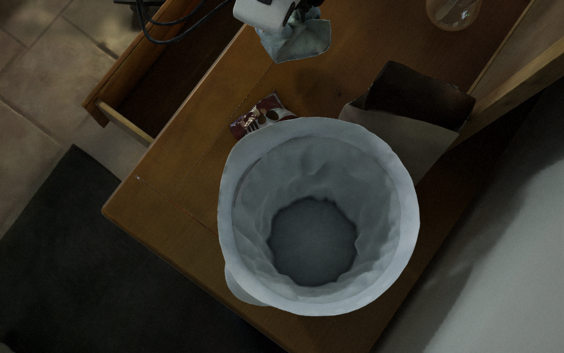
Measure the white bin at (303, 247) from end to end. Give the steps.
True size ≈ 24.0 cm
Endpoints: (217, 216), (419, 216)
Size in pixels = 419 − 217 = 202 px
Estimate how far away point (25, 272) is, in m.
1.97
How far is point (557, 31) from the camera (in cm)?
75.7
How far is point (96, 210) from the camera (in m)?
2.00
